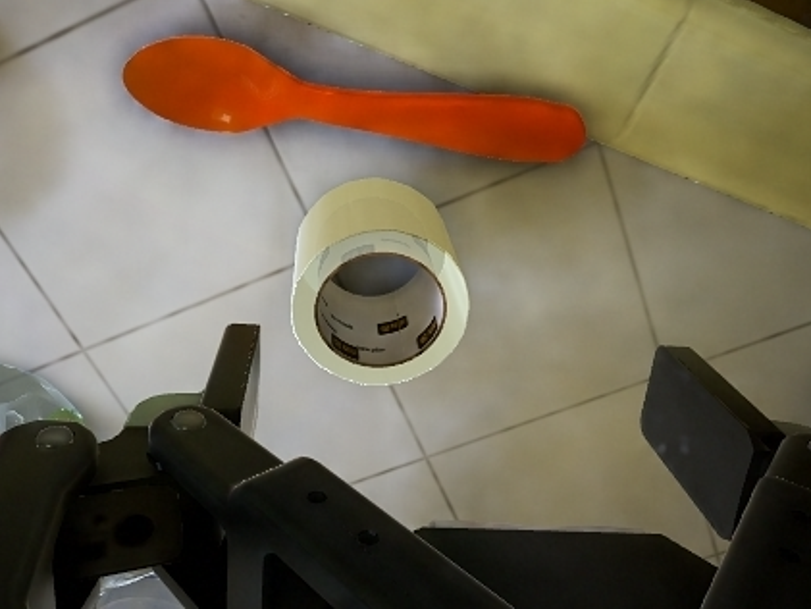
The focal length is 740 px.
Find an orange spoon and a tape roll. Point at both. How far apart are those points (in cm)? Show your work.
Orange spoon: pixel (251, 95), depth ≈ 25.0 cm
Tape roll: pixel (405, 320), depth ≈ 26.7 cm
Gap across the image ≈ 9.5 cm
Depth gap = 26.7 - 25.0 = 1.7 cm
Distance = √(gap across the image² + depth gap²) = √(9.5² + 1.7²) = 9.7 cm
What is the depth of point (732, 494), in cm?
12.7
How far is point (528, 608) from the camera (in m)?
0.083
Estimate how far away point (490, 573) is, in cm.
8.8
